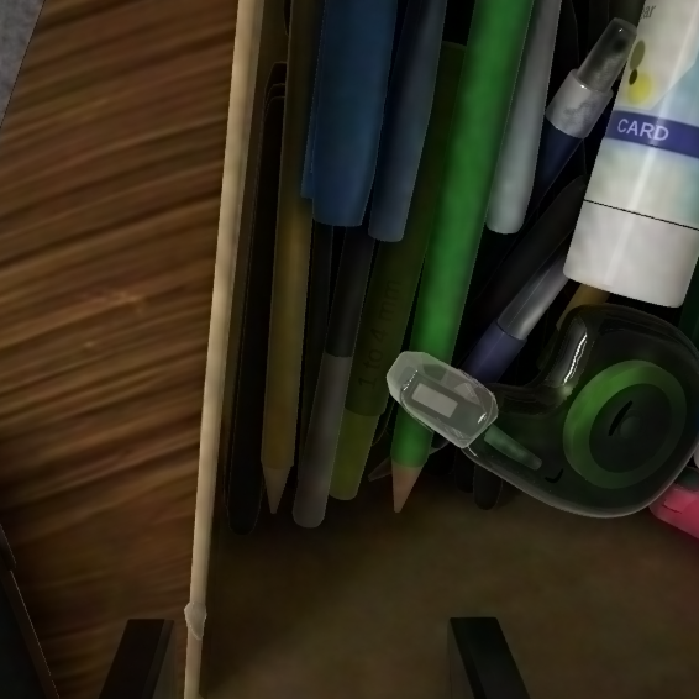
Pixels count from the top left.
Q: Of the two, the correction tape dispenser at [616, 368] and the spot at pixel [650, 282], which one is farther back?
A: The correction tape dispenser at [616, 368].
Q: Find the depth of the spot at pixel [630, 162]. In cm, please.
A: 20.7 centimetres.
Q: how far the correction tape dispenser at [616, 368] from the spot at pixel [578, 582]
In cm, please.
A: 5.3 centimetres.
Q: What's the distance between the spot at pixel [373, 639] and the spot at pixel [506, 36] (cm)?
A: 12.6 centimetres.
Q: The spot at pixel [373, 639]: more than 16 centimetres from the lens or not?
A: Yep.
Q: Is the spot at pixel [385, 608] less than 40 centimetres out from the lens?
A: Yep.
